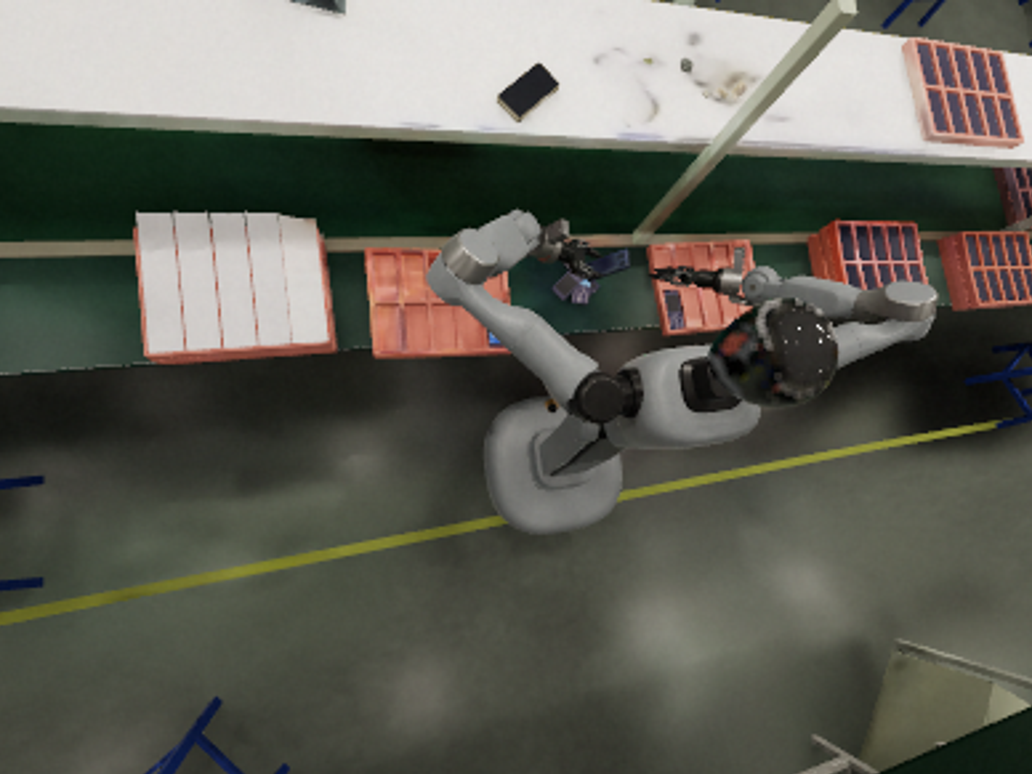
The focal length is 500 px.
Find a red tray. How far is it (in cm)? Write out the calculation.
Position in the image: (208, 264)
Opposite edges: (227, 213), (237, 353)
Size in pixels = sqrt((237 - 227)**2 + (353 - 213)**2) = 140 px
Physical size ~ 34.8 cm
Depth = focal length * physical size / size in pixels = 500 * 34.8 / 140 = 124.3 cm
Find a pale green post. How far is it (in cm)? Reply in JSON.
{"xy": [687, 182], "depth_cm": 136.7}
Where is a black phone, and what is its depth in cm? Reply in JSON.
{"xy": [522, 99], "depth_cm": 109.8}
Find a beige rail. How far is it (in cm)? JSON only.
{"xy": [54, 251], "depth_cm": 122.6}
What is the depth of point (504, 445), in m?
1.965
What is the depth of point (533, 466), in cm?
195.7
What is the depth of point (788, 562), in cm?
257.6
